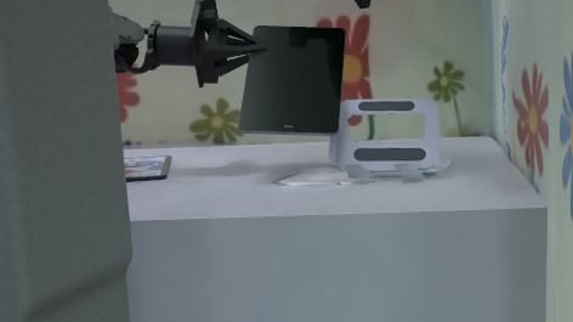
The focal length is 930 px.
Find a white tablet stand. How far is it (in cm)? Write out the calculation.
Pixel: (418, 158)
Edges: (330, 140), (439, 137)
Apparent span = √((439 − 330)² + (140 − 137)²) = 109 px
Physical span ≈ 15.1 cm
Depth = focal length × physical span ÷ apparent span = 930 × 15.1 ÷ 109 = 128.8 cm
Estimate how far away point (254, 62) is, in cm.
134.1
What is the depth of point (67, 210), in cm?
73.0
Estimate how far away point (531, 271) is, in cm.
107.6
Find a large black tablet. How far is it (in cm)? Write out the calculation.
Pixel: (305, 66)
Edges: (246, 77), (342, 84)
Apparent span = √((342 − 246)² + (84 − 77)²) = 96 px
Physical span ≈ 13.7 cm
Depth = focal length × physical span ÷ apparent span = 930 × 13.7 ÷ 96 = 132.7 cm
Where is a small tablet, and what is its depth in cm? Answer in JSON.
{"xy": [145, 165], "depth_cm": 143.1}
